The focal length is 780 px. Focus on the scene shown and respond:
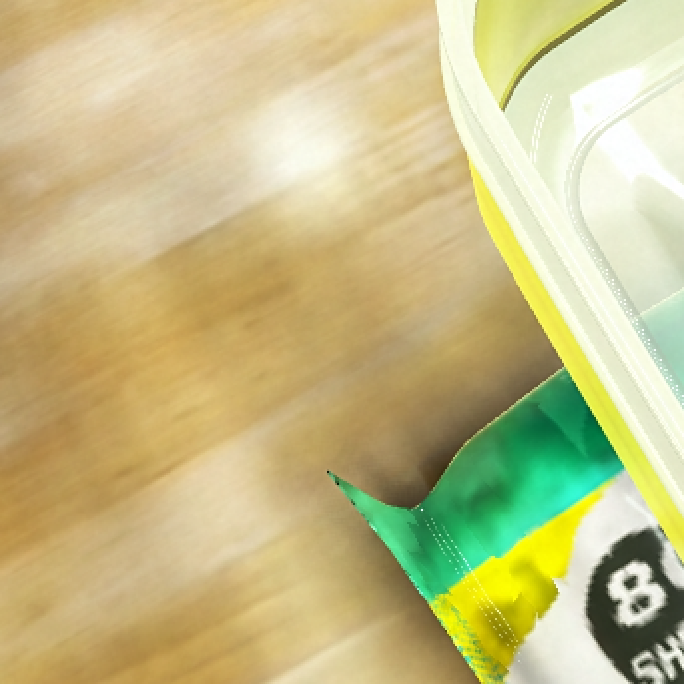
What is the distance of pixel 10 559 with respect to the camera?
19.3 cm

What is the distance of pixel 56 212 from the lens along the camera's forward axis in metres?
0.21

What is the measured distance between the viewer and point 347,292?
0.20 meters

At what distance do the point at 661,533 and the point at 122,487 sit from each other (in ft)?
0.40

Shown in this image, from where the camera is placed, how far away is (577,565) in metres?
0.14

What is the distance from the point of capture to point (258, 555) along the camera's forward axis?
18.5 centimetres

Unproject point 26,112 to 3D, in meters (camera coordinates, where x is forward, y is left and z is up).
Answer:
(0.224, 0.091, 0.067)

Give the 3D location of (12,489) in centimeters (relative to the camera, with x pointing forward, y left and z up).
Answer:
(19.7, 8.1, -3.6)

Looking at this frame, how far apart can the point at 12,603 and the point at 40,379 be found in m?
0.05

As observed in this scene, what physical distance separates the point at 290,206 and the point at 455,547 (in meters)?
0.10

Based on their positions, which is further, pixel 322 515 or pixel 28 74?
pixel 28 74

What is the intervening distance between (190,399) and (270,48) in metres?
0.10

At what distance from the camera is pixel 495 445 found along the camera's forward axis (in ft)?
0.52

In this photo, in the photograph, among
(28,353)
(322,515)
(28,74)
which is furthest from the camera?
(28,74)

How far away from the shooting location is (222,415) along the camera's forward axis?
7.64 inches

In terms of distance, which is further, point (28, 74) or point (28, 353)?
point (28, 74)

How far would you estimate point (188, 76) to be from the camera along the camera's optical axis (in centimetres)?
21.9

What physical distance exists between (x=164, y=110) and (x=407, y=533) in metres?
0.13

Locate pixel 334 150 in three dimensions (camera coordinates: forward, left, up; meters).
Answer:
(0.207, 0.002, 0.052)

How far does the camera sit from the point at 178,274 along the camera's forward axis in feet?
0.67

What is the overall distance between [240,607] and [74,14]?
6.91 inches

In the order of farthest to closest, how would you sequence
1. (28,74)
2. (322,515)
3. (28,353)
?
(28,74) > (28,353) > (322,515)
